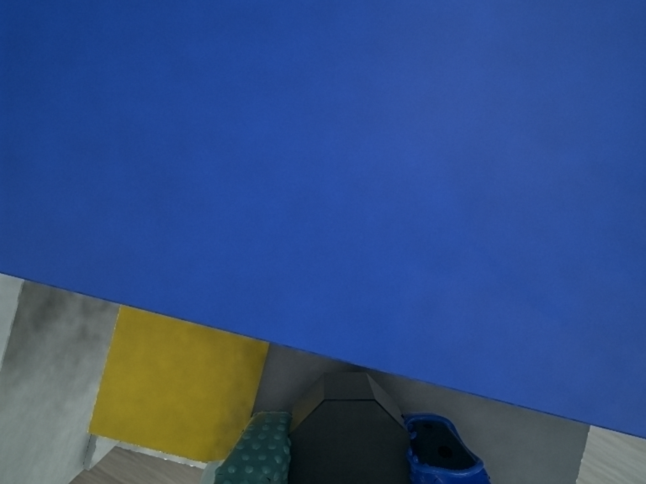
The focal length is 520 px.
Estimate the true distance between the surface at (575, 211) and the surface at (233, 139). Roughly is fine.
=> My estimate is 4 centimetres.
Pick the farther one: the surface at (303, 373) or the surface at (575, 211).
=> The surface at (303, 373) is further away.
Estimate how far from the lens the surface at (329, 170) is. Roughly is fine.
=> Depth: 6 centimetres.
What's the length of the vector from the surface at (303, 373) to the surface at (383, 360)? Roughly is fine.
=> approx 7 centimetres
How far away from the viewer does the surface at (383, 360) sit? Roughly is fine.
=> It's roughly 6 centimetres from the lens.
